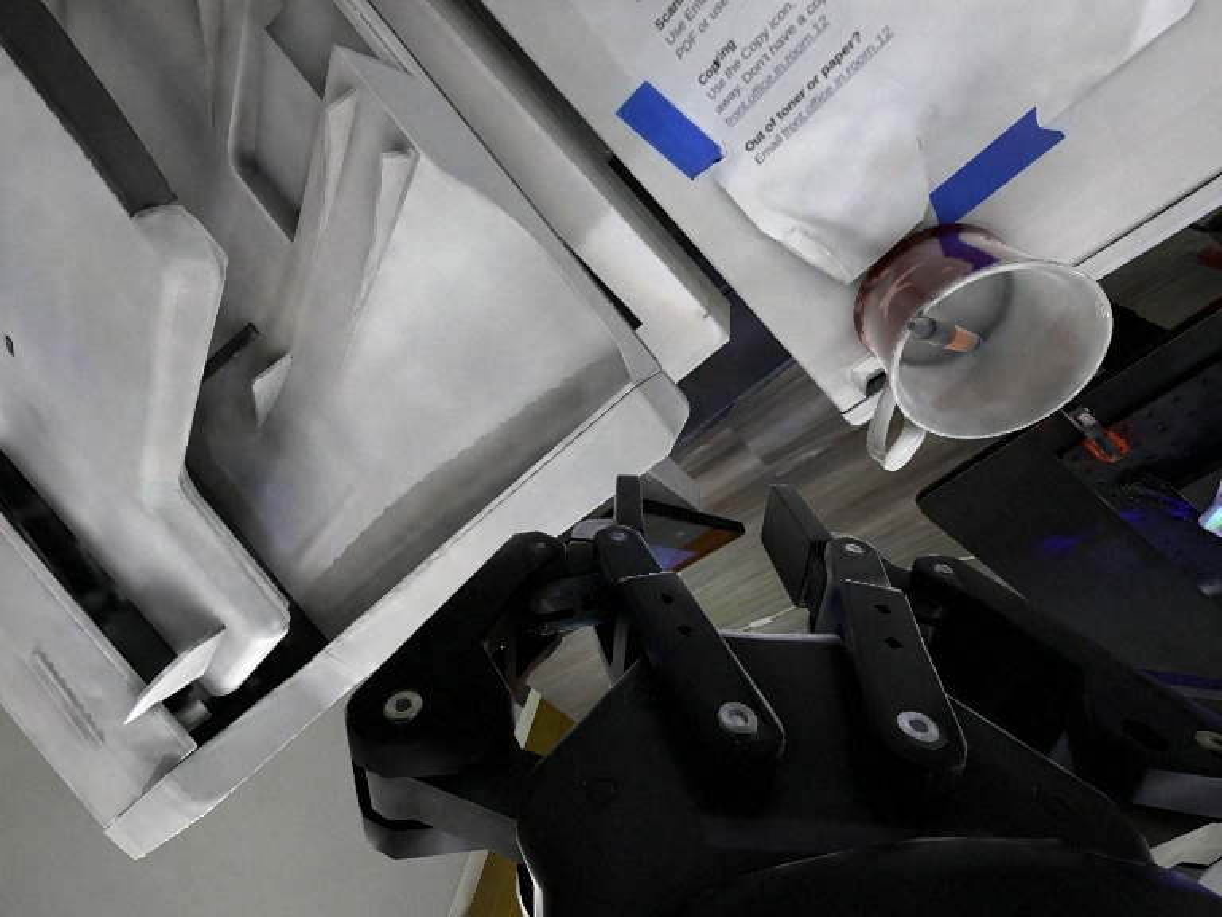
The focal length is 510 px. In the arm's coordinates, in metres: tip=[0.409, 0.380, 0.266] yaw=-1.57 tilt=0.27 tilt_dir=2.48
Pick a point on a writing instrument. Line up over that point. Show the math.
Writing instrument: at (930, 330)
Spot straight below the gripper: (715, 260)
Error right in the picture ≈ 0.096 m
Error up in the picture ≈ 0.032 m (measured parallel to the ground, though from here the point appears below the landing spot)
Picture right, in the arm's axes = (cos(yaw), sin(yaw)) = (cos(-1.57), sin(-1.57)) = (0.001, -1.000)
Picture up, in the arm's axes = (-sin(yaw), cos(yaw)) = (1.000, 0.001)
Move = error right * picture right + error up * picture up = 0.096 * (0.001, -1.000) + 0.032 * (1.000, 0.001) = (0.032, -0.096) m
Goal = tip + move = (0.409, 0.380) + (0.032, -0.096) = (0.441, 0.284) m
Length of the move = sqrt(0.032^2 + (-0.096)^2) = 0.101 m
Lined up already (within 0.02 m)? 0.101 >= 0.02, so no
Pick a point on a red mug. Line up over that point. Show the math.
Red mug: at (1027, 333)
Spot straight below the gripper: (715, 260)
Error right in the picture ≈ 0.175 m
Error up in the picture ≈ 0.017 m (measured parallel to the ground, though from here the point appears below the landing spot)
Picture right, in the arm's axes = (cos(yaw), sin(yaw)) = (cos(-1.57), sin(-1.57)) = (0.001, -1.000)
Picture up, in the arm's axes = (-sin(yaw), cos(yaw)) = (1.000, 0.001)
Move = error right * picture right + error up * picture up = 0.175 * (0.001, -1.000) + 0.017 * (1.000, 0.001) = (0.017, -0.175) m
Goal = tip + move = (0.409, 0.380) + (0.017, -0.175) = (0.426, 0.205) m
Length of the move = sqrt(0.017^2 + (-0.175)^2) = 0.176 m
Lined up already (within 0.02 m)? 0.176 >= 0.02, so no
